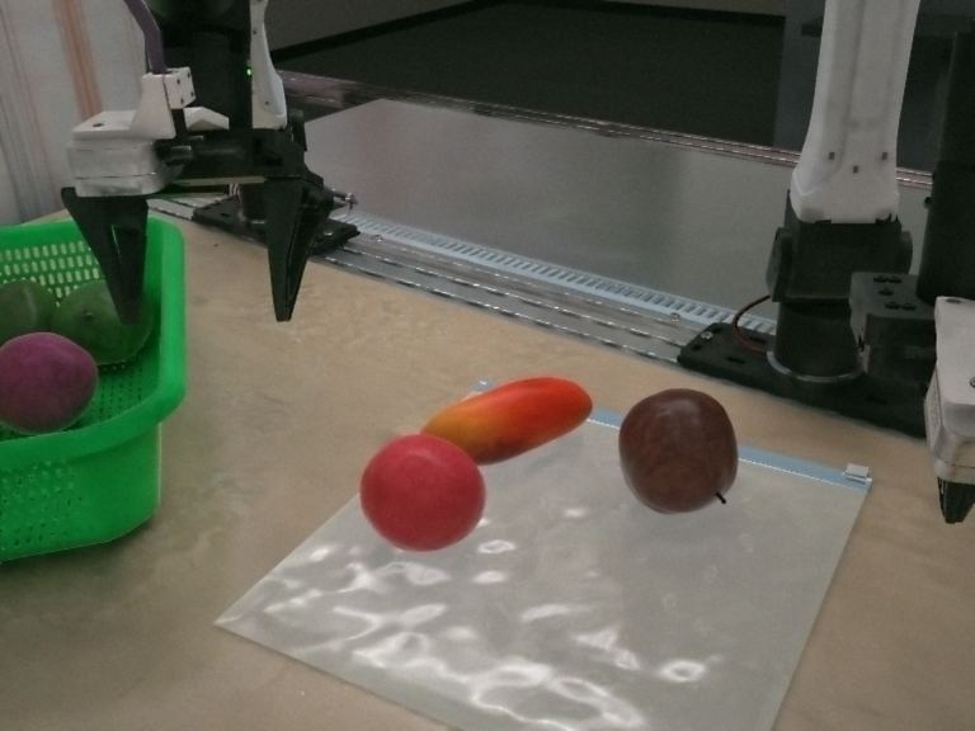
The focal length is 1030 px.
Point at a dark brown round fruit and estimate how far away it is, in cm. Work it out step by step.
Position in the image: (665, 428)
Opposite edges: (669, 389), (686, 512)
Apparent span = √((686 − 669)² + (512 − 389)²) = 124 px
True span ≈ 7.5 cm
Distance from the camera = focal length × true span ÷ apparent span = 1030 × 7.5 ÷ 124 = 62.3 cm
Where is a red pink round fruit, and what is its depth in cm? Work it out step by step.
Position in the image: (443, 501)
Opposite edges: (378, 450), (465, 537)
Apparent span = √((465 − 378)² + (537 − 450)²) = 123 px
True span ≈ 7.2 cm
Distance from the camera = focal length × true span ÷ apparent span = 1030 × 7.2 ÷ 123 = 60.3 cm
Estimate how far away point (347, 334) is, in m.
0.89
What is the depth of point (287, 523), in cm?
65.9
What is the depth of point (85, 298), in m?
0.82
